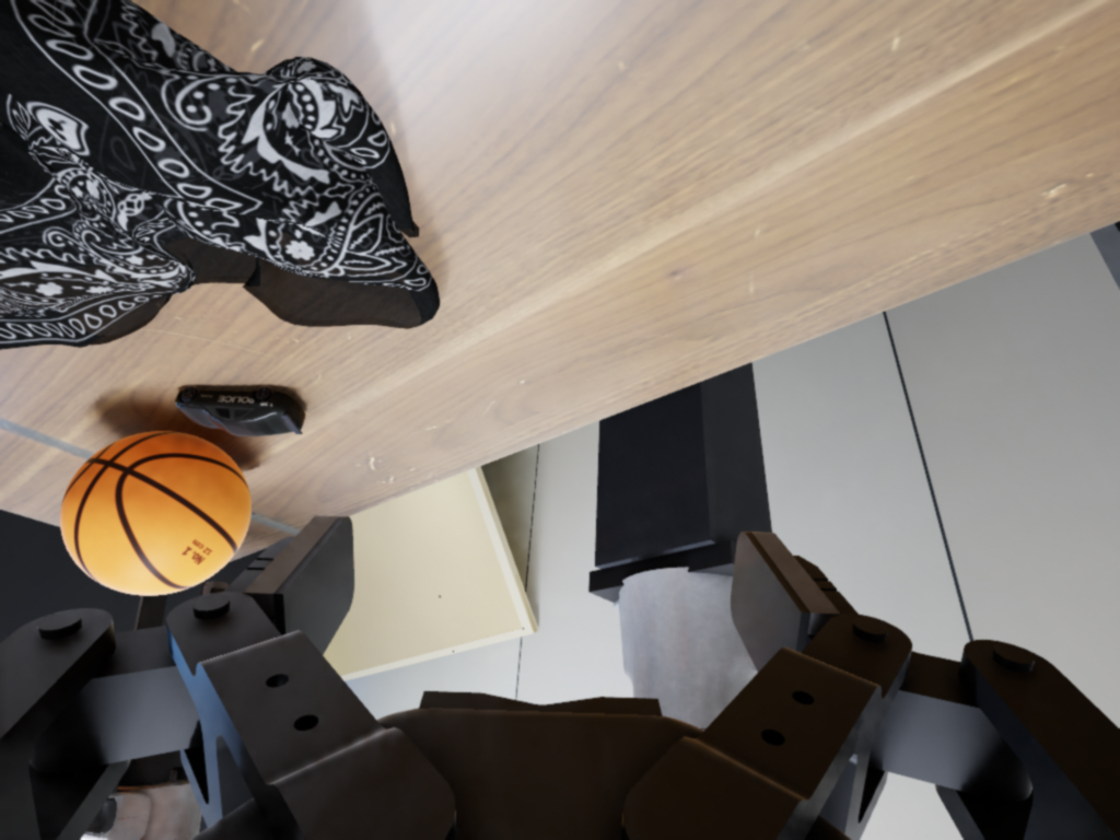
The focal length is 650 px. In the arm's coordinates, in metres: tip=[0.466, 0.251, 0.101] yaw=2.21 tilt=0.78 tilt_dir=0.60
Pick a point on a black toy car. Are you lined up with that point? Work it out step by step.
Black toy car: pixel (226, 408)
Where the gripper would land if lowered vertically: (579, 98)
Error right in the picture ~ -0.217 m
Error up in the picture ~ -0.221 m
Picture right, in the arm's axes = (cos(yaw), sin(yaw)) = (cos(2.21), sin(2.21)) = (-0.597, 0.803)
Picture up, in the arm's axes = (-sin(yaw), cos(yaw)) = (-0.803, -0.597)
Move = error right * picture right + error up * picture up = -0.217 * (-0.597, 0.803) + (-0.221) * (-0.803, -0.597) = (0.307, -0.042) m
Goal = tip + move = (0.466, 0.251) + (0.307, -0.042) = (0.773, 0.209) m
Distance to move = sqrt(0.307**2 + (-0.042)**2) = 0.310 m
Lined up (within 0.02 m)? 0.310 >= 0.02, so no
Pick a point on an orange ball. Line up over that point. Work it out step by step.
Orange ball: pixel (166, 510)
Where the gripper would land if lowered vertically: (579, 98)
Error right in the picture ~ -0.251 m
Error up in the picture ~ -0.256 m
Picture right, in the arm's axes = (cos(yaw), sin(yaw)) = (cos(2.21), sin(2.21)) = (-0.597, 0.803)
Picture up, in the arm's axes = (-sin(yaw), cos(yaw)) = (-0.803, -0.597)
Move = error right * picture right + error up * picture up = -0.251 * (-0.597, 0.803) + (-0.256) * (-0.803, -0.597) = (0.355, -0.049) m
Goal = tip + move = (0.466, 0.251) + (0.355, -0.049) = (0.821, 0.202) m
Distance to move = sqrt(0.355**2 + (-0.049)**2) = 0.358 m
Lined up to begin with (within 0.02 m)? 0.358 >= 0.02, so no
